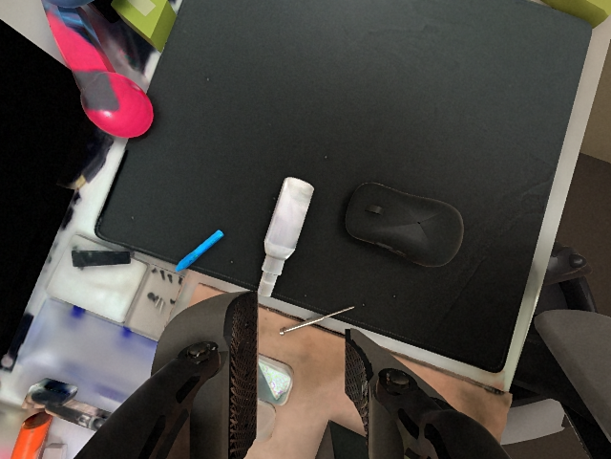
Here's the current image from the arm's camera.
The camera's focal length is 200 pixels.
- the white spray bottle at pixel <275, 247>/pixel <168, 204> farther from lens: pixel <168, 204>
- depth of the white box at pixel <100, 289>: 7.9 inches
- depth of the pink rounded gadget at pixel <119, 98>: 6.9 inches
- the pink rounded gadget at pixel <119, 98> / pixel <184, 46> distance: 3.9 inches
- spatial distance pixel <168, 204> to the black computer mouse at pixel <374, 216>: 8.3 inches
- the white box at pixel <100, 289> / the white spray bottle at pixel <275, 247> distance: 7.4 inches
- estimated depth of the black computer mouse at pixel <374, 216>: 7.1 inches
